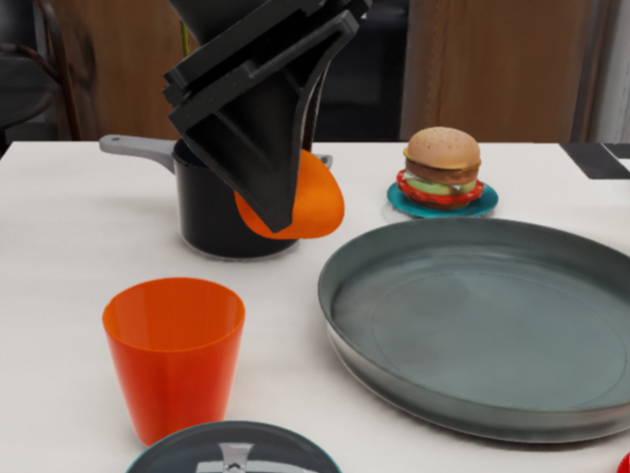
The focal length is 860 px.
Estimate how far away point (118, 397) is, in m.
0.53
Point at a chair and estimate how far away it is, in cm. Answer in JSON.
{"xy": [19, 82], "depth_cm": 217.7}
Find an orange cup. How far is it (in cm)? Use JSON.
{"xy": [178, 345], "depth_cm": 52.0}
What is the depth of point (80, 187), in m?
0.83
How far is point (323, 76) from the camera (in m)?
0.46
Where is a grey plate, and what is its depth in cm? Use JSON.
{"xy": [413, 291], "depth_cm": 64.6}
